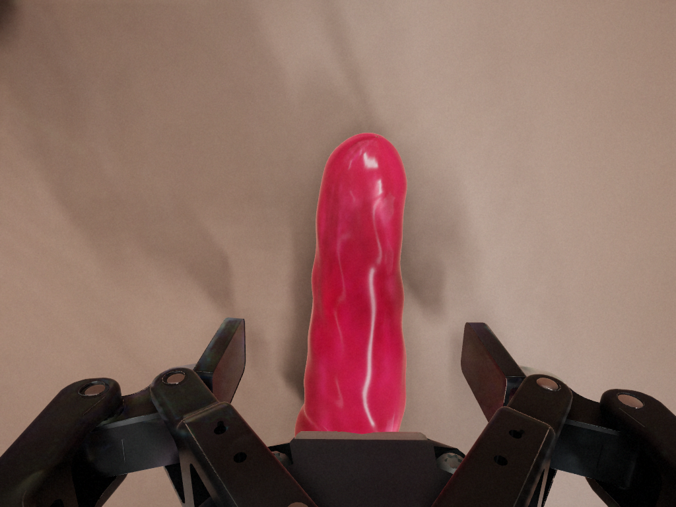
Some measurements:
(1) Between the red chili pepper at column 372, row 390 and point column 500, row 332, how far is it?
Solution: Approximately 73 mm
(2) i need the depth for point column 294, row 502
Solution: Approximately 62 mm
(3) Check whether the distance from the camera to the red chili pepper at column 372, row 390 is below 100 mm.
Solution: No
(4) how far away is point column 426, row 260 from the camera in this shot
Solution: Approximately 161 mm
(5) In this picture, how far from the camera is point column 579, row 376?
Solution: Approximately 178 mm
